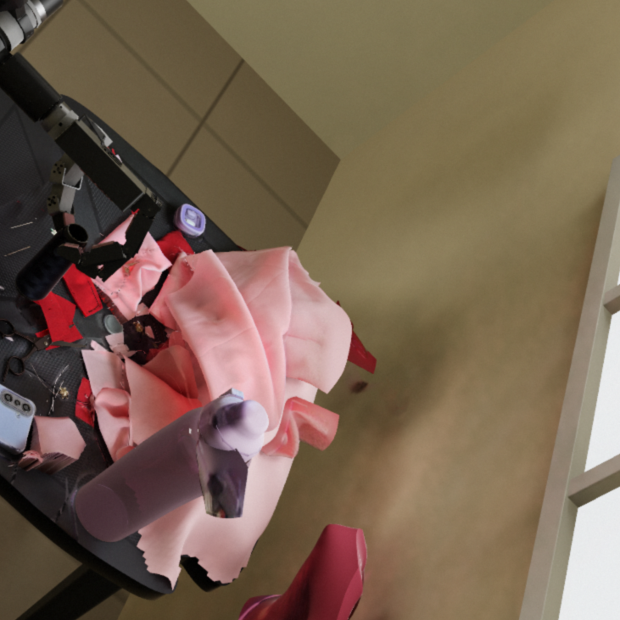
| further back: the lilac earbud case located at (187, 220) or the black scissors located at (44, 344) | lilac earbud case |
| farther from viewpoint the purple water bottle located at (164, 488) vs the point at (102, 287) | point at (102, 287) |
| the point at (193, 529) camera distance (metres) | 2.17 |
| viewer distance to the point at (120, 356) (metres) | 2.30 |
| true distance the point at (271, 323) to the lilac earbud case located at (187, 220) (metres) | 0.29 |
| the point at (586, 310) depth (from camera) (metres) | 2.34 |
